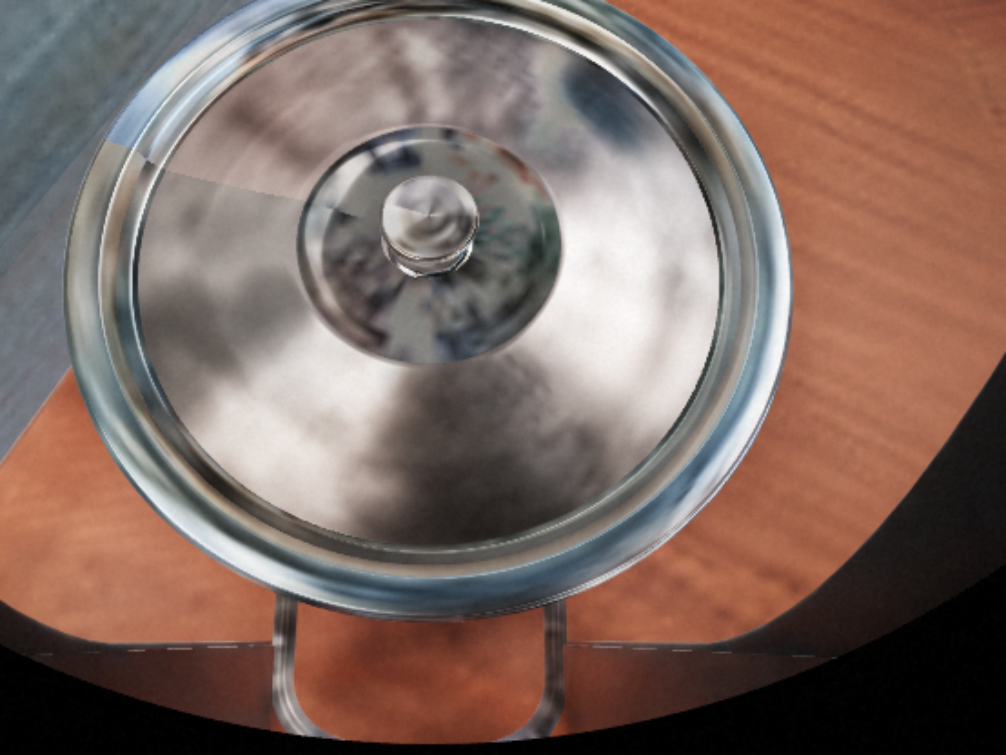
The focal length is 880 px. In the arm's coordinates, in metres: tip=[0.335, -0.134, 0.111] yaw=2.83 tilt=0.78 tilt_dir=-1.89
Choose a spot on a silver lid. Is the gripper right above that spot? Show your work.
Silver lid: at (565, 371)
Spot straight below the gripper: (413, 674)
Error right in the image ≈ 0.020 m
Error up in the image ≈ 0.036 m
Image right, in the arm's axes = (cos(yaw), sin(yaw)) = (cos(2.83), sin(2.83)) = (-0.952, 0.307)
Image up, in the arm's axes = (-sin(yaw), cos(yaw)) = (-0.307, -0.952)
Move = error right · image right + error up · image up = 0.020 · (-0.952, 0.307) + 0.036 · (-0.307, -0.952) = (-0.030, -0.028) m
Goal = tip + move = (0.335, -0.134) + (-0.030, -0.028) = (0.305, -0.162) m
Distance to move = √((-0.030)² + (-0.028)²) = 0.041 m
Lined up (within 0.02 m)? 0.041 ≥ 0.02, so no
